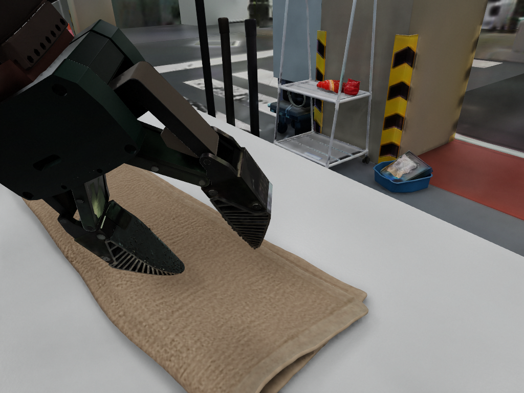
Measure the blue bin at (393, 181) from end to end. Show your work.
Real size ≈ 28.8 cm
Edge pixels: (380, 185), (428, 164)
Apparent size = √((428 − 380)² + (185 − 164)²) = 52 px
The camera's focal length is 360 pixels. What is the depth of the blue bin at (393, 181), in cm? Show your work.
Distance from the camera = focal length × real size / apparent size = 360 × 28.8 / 52 = 199.4 cm
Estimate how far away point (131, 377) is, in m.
0.268
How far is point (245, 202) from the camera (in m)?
0.207
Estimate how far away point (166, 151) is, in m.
0.194
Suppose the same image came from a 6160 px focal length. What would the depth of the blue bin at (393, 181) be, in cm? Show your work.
Distance from the camera = focal length × real size / apparent size = 6160 × 28.8 / 52 = 3411.7 cm
